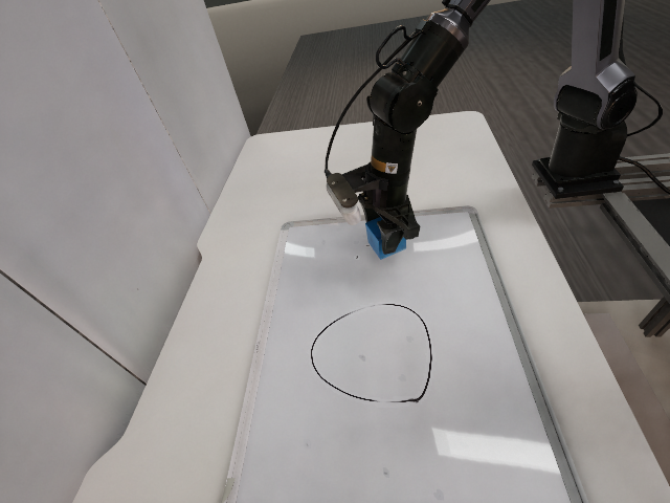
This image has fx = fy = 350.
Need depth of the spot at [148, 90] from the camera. 642 mm
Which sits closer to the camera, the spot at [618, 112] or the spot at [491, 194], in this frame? the spot at [618, 112]
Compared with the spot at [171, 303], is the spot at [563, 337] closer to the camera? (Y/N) Y
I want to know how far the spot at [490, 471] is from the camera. 387 mm
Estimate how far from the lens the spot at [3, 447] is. 372 mm
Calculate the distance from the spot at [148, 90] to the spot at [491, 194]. 705 mm
